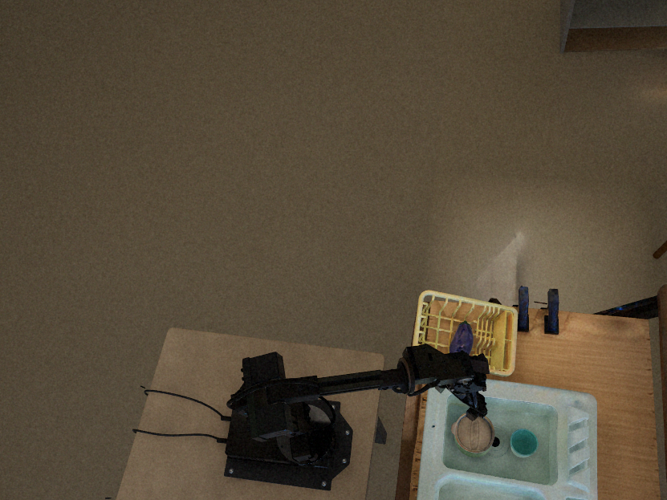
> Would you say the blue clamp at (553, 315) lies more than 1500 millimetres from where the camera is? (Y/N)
N.
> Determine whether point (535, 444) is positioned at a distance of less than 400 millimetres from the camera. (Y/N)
N.
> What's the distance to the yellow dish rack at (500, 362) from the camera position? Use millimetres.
1066 millimetres.
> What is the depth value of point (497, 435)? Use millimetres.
1023 millimetres.
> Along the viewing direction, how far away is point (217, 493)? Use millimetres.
1099 millimetres.
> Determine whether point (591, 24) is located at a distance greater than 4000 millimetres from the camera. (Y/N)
N.
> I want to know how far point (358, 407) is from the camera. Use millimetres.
1129 millimetres.
